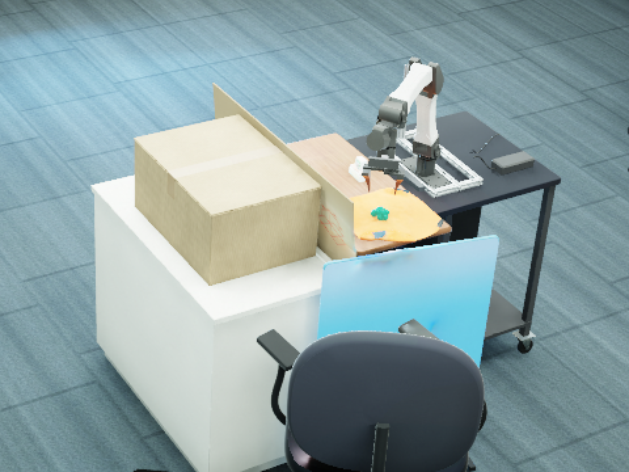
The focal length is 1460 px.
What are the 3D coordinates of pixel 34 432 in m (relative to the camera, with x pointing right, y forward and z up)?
(-0.899, 4.688, -0.630)

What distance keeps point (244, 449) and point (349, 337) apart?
3.554ft

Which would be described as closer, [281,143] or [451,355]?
[451,355]

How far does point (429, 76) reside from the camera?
441.0 cm

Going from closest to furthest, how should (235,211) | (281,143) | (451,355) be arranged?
1. (451,355)
2. (235,211)
3. (281,143)

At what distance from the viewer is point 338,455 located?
12.308ft

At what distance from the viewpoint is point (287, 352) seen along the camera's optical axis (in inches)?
154.25

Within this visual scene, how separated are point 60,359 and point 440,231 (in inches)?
57.60

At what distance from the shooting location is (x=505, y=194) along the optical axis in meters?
4.714

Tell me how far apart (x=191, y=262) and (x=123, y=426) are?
728 millimetres

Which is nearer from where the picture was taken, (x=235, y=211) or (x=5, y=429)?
(x=235, y=211)

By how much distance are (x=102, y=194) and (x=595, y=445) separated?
1.807m

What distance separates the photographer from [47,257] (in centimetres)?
554.1

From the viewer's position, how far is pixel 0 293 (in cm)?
532.5

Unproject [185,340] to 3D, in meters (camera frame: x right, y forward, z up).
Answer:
(-0.385, 4.350, -0.310)

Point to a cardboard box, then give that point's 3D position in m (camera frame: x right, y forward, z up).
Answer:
[222,222], at (-0.263, 4.162, 0.039)

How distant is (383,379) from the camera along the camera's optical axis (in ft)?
11.733

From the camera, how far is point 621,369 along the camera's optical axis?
17.005 feet
